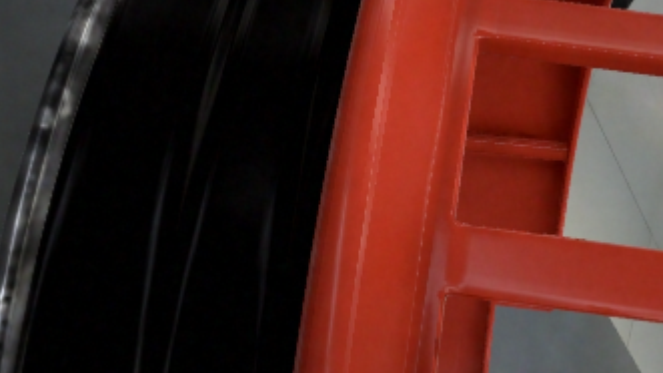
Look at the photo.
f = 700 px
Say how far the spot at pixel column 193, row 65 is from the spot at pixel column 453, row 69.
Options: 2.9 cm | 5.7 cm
2.9 cm
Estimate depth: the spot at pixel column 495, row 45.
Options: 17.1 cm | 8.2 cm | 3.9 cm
8.2 cm
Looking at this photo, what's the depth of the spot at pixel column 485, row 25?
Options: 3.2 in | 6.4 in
3.2 in
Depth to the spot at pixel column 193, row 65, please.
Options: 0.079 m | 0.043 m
0.079 m
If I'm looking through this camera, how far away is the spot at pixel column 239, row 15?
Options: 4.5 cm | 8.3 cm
8.3 cm
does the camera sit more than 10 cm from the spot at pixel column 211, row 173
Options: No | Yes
No
